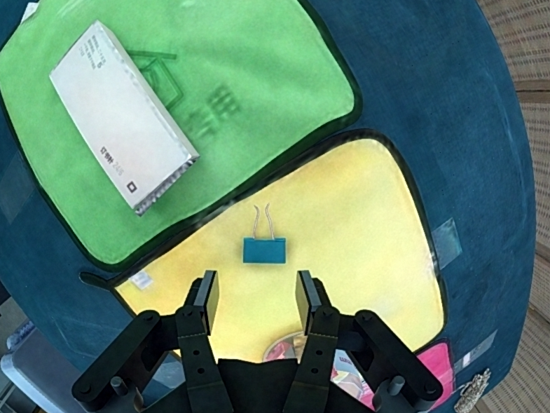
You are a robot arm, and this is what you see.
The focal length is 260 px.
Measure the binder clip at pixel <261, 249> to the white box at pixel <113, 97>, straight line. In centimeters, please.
They're about 15.3 cm apart.
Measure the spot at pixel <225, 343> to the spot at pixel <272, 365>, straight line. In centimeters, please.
They're about 17.4 cm apart.
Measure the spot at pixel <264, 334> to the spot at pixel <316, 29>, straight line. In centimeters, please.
They're about 26.6 cm apart.
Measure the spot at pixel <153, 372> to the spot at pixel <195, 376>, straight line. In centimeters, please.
They're about 4.3 cm apart.
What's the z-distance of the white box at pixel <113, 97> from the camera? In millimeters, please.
Maybe 132 mm.
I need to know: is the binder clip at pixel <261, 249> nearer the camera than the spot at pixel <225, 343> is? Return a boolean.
true
